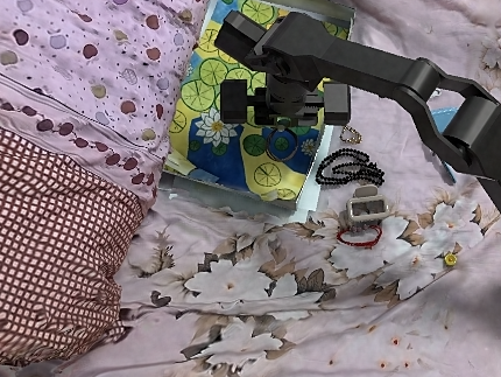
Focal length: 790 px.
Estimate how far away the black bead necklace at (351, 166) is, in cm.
122.0
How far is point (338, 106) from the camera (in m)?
1.122
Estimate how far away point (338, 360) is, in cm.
112.6
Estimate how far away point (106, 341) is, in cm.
112.4
